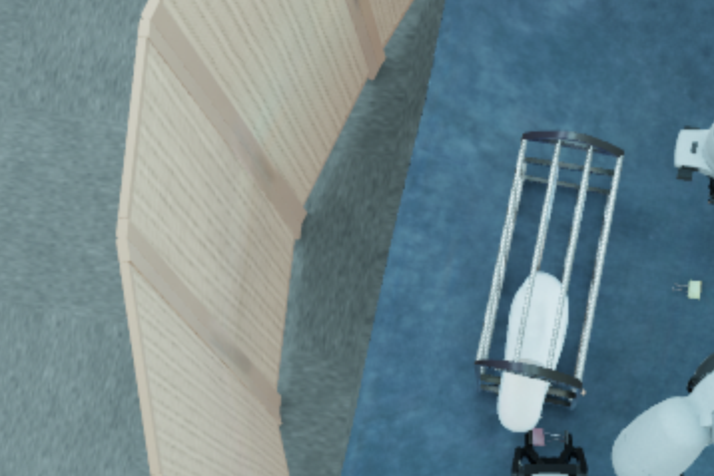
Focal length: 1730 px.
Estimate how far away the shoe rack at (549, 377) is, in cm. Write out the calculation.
Physical size: about 42.7 cm
Edges: (529, 377), (576, 133)
Size in pixels = sqrt((576 - 529)^2 + (377 - 133)^2) = 248 px
Depth = focal length * physical size / size in pixels = 1730 * 42.7 / 248 = 297.9 cm
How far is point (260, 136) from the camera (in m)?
3.500
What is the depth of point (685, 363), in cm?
326.5
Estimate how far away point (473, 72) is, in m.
3.431
